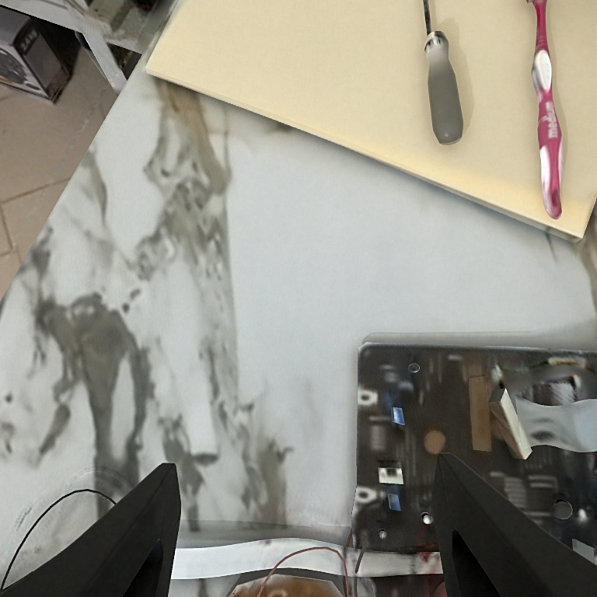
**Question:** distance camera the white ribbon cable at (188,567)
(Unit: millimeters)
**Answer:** Depth: 263 millimetres.

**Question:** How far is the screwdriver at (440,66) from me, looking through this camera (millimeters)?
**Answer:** It's about 325 millimetres away.

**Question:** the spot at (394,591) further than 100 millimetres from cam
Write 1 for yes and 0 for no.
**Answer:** 1

